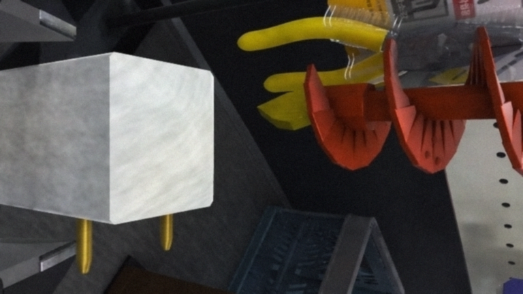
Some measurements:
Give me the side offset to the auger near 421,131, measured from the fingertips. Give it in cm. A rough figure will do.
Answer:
14 cm right
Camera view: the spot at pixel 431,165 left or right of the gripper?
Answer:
right
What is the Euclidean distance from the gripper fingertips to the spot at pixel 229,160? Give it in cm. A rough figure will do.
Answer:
39 cm
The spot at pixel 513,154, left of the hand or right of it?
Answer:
right
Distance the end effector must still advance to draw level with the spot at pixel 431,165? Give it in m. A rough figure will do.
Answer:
0.05 m
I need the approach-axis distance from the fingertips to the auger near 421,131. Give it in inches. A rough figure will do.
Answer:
2 in
